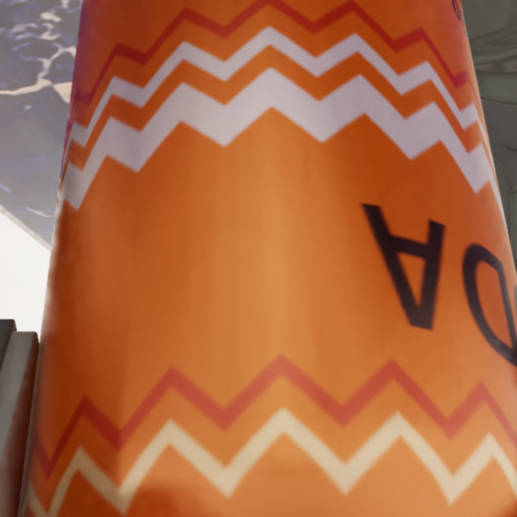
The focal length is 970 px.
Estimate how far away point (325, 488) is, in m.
0.091
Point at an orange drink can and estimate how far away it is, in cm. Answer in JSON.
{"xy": [192, 370], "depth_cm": 9.9}
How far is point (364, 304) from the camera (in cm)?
10.2
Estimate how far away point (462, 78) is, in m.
0.138
